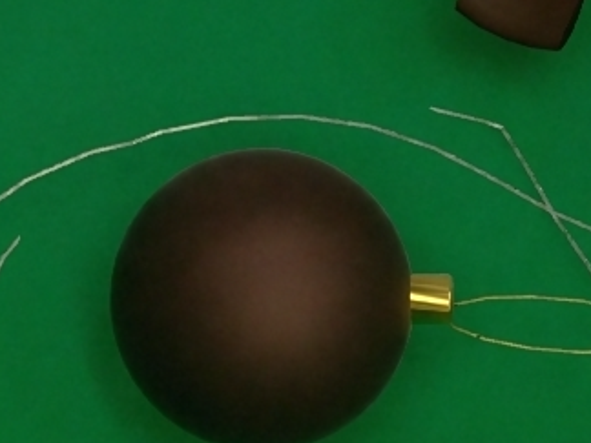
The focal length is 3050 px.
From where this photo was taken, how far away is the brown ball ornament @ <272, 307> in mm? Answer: 381
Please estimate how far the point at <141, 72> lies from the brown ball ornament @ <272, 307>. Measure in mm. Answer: 72
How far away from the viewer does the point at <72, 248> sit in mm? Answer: 427
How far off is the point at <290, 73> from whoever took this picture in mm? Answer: 442
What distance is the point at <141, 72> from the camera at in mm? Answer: 442
